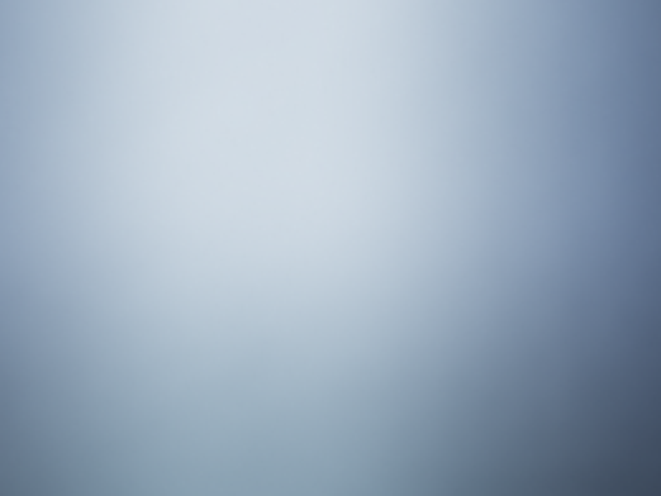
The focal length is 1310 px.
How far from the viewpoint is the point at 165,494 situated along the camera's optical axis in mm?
69

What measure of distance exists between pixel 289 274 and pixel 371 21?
14 millimetres

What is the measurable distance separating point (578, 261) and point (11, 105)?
31mm

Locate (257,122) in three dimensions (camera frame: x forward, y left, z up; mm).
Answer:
(70, 4, 7)

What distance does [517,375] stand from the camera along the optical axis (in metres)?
0.069

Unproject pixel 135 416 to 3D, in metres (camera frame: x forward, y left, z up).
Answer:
(0.070, 0.010, -0.009)

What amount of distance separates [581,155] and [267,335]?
0.063 ft

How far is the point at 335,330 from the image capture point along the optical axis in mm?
69

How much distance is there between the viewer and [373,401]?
2.72 inches

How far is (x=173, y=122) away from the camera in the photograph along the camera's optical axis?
0.070m

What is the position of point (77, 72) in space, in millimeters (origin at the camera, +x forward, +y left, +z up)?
(71, 14, 9)

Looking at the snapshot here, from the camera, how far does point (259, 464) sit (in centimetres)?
6.9

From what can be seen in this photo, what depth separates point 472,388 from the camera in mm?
69

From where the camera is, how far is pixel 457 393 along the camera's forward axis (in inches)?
2.71

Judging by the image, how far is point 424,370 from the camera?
0.226ft
